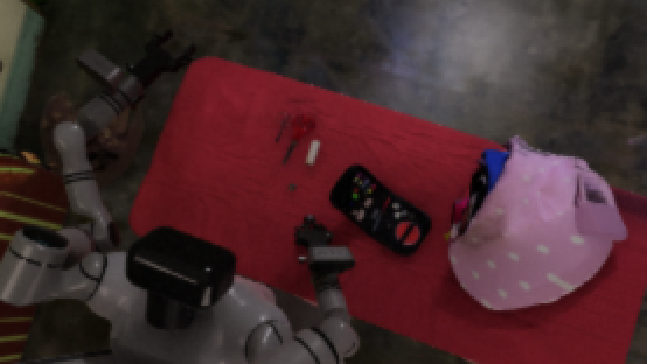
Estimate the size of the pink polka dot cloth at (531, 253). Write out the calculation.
Real span ≈ 37.8 cm
Edge pixels: (503, 309), (581, 160)
Apparent span = sqrt((581 - 503)^2 + (309 - 160)^2) = 168 px
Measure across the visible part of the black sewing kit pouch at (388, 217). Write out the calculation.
Real span ≈ 26.1 cm
Edge pixels: (336, 179), (422, 242)
Apparent span = sqrt((422 - 336)^2 + (242 - 179)^2) = 107 px
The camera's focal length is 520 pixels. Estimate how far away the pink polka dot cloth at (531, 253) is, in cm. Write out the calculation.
Distance = focal length * real span / apparent span = 520 * 37.8 / 168 = 117.0 cm
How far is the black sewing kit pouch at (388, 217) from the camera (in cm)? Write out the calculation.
Distance = focal length * real span / apparent span = 520 * 26.1 / 107 = 126.8 cm
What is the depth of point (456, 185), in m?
1.27
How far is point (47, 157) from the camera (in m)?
2.16
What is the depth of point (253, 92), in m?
1.37
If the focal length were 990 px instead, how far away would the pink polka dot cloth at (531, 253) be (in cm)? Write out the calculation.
Distance = focal length * real span / apparent span = 990 * 37.8 / 168 = 222.8 cm
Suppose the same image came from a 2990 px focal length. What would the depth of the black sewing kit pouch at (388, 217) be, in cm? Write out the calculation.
Distance = focal length * real span / apparent span = 2990 * 26.1 / 107 = 729.3 cm
